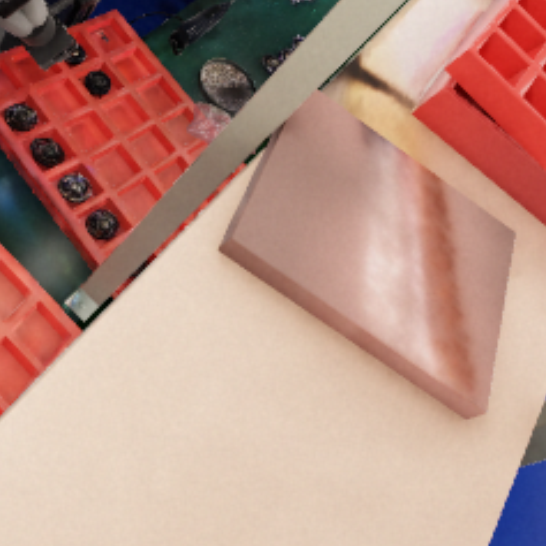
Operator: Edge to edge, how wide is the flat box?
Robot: 30.3 centimeters.
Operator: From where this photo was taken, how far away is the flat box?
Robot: 84.8 centimeters.
